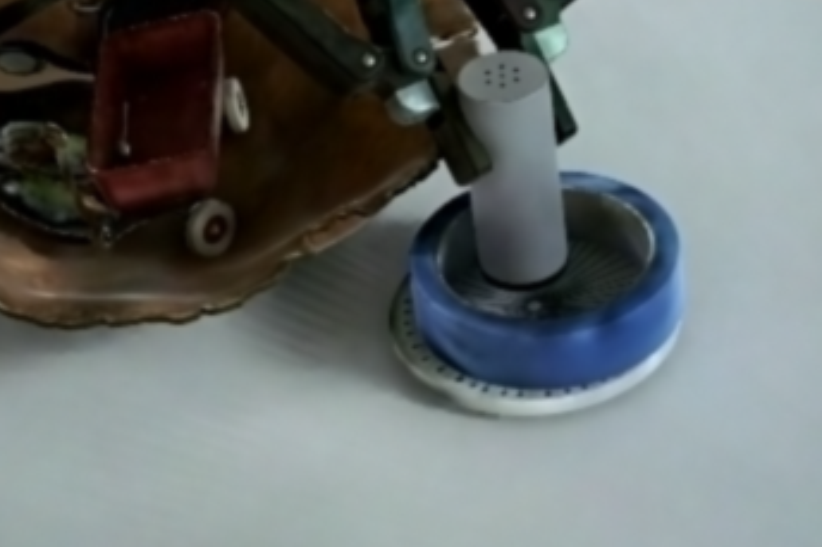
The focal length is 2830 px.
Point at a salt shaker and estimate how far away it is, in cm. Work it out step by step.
Location: (510, 87)
Edge pixels: (499, 50), (525, 284)
Apparent span = √((525 − 499)² + (284 − 50)²) = 235 px
Physical span ≈ 8.5 cm
Depth = focal length × physical span ÷ apparent span = 2830 × 8.5 ÷ 235 = 102.4 cm
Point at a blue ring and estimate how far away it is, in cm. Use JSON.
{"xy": [610, 223], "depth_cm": 102.0}
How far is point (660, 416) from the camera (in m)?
0.963
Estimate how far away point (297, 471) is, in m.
0.968
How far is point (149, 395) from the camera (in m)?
1.013
